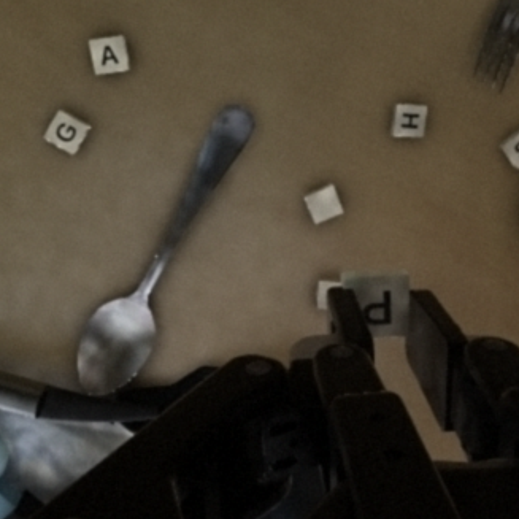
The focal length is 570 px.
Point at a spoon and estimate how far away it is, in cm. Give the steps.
Position in the image: (99, 353)
Edge pixels: (90, 394), (235, 104)
Apparent size = √((235 − 90)² + (394 − 104)²) = 324 px
Real size ≈ 19.6 cm
Distance from the camera = focal length × real size ÷ apparent size = 570 × 19.6 ÷ 324 = 34.5 cm
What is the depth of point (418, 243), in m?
0.36
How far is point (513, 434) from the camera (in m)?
0.10
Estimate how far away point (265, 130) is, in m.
0.34
